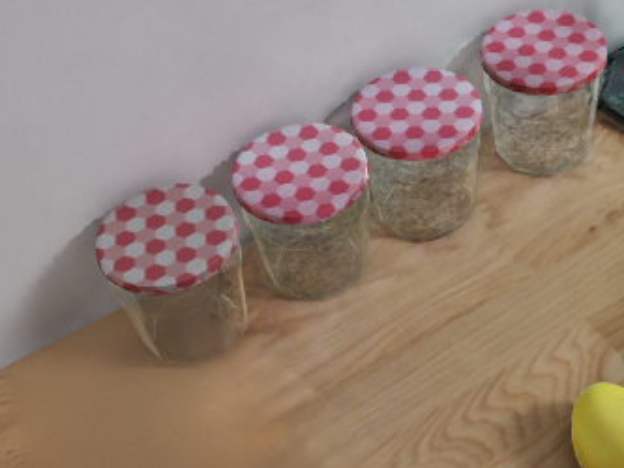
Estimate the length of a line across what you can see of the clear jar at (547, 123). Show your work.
Real size ≈ 7.3 cm
Edges: (492, 123), (593, 124)
Size in pixels = sqrt((593 - 492)^2 + (124 - 123)^2) = 101 px
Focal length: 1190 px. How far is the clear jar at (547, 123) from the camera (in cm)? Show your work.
Depth = focal length * real size / size in pixels = 1190 * 7.3 / 101 = 86.0 cm
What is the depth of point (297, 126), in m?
0.800
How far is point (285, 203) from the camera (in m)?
0.753
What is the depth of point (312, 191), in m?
0.758
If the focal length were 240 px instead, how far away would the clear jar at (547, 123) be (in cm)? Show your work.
Depth = focal length * real size / size in pixels = 240 * 7.3 / 101 = 17.3 cm
